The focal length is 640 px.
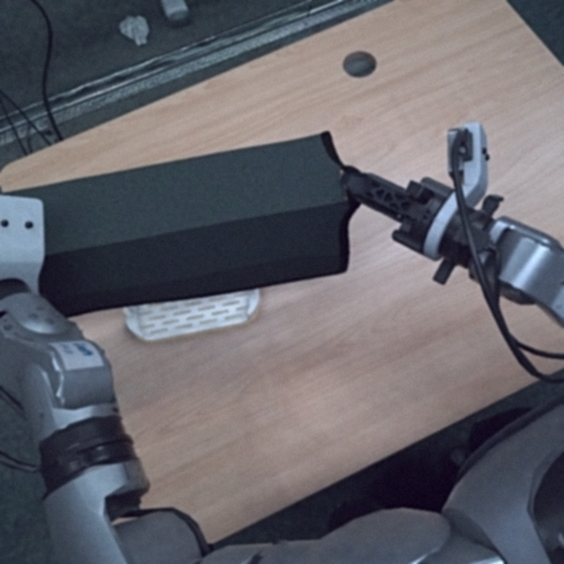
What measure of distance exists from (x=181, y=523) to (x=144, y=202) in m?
0.316

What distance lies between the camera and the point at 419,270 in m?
0.803

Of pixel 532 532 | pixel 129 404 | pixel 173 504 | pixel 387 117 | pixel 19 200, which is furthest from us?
pixel 387 117

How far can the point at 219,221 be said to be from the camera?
2.013ft

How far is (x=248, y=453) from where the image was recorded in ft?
2.400

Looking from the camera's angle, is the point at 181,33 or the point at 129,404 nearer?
the point at 129,404

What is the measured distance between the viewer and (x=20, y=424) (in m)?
1.421

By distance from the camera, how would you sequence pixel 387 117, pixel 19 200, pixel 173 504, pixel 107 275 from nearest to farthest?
pixel 19 200, pixel 107 275, pixel 173 504, pixel 387 117

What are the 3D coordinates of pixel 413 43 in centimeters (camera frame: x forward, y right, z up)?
(94.9, 19.5, 35.4)

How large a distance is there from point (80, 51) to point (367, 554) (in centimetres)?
187.0

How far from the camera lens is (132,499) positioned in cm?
42.0

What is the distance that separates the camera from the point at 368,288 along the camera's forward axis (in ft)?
2.624

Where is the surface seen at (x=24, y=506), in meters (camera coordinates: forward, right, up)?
(1.349, -0.543, -0.473)

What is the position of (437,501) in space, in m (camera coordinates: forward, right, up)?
(1.273, 0.309, -0.437)

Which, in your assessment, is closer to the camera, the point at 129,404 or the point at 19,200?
the point at 19,200

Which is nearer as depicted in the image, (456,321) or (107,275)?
(107,275)

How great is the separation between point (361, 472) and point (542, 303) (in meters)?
0.903

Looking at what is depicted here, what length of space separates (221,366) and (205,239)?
0.680ft

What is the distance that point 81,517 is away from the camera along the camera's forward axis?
15.54 inches

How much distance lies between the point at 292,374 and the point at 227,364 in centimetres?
8.0

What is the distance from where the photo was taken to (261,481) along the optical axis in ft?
2.356

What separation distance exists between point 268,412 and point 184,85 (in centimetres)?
126.7

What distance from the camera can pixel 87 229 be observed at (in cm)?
61.5
